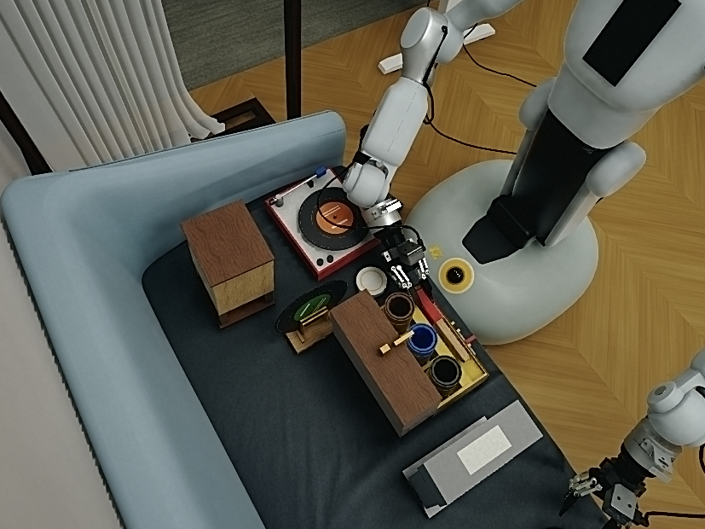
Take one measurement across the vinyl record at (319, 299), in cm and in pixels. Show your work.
Physical size ≈ 17.3 cm
Edge pixels: (274, 327), (346, 284)
Apparent size = √((346 − 274)² + (327 − 284)²) = 84 px
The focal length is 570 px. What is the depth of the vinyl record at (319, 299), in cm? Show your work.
Depth = focal length × physical size / apparent size = 570 × 17.3 / 84 = 117.4 cm
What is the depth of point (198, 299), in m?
1.307
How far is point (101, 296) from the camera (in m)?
0.974
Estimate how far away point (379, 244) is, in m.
1.408
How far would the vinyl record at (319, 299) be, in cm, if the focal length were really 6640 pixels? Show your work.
Depth = focal length × physical size / apparent size = 6640 × 17.3 / 84 = 1367.5 cm
